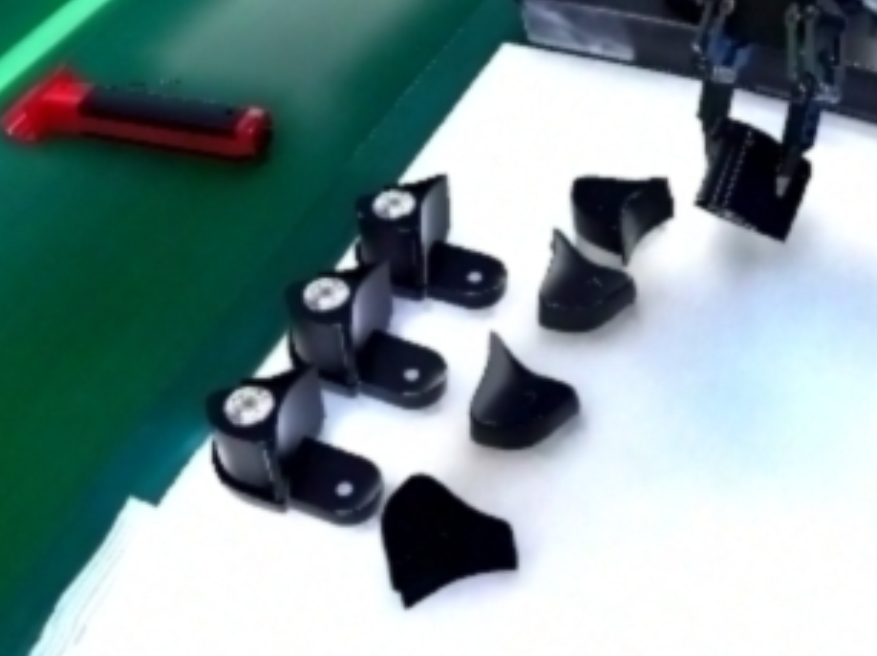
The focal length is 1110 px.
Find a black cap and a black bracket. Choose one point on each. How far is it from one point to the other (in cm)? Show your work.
Black cap: at (457, 537), depth ≈ 56.1 cm
Black bracket: at (282, 448), depth ≈ 59.2 cm
Offset in the image plane ≈ 10.2 cm
Depth offset = 59.2 - 56.1 = 3.1 cm
Distance = √(offset in the image plane² + depth offset²) = √(10.2² + 3.1²) = 10.7 cm
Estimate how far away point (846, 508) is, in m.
0.582
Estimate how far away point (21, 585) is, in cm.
61.2
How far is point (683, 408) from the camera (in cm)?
63.6
